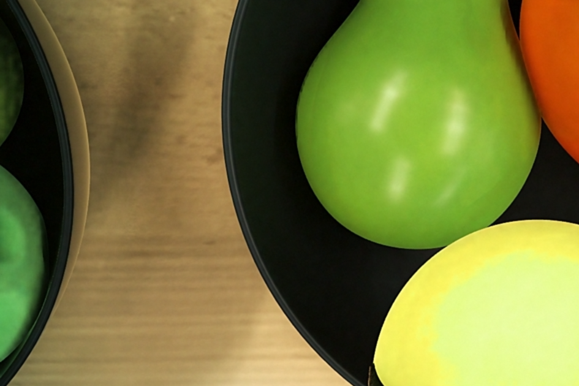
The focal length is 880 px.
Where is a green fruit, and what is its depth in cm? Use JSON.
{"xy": [394, 121], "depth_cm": 20.5}
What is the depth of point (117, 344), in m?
0.291
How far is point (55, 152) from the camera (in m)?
0.268
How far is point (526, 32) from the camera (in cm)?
21.8
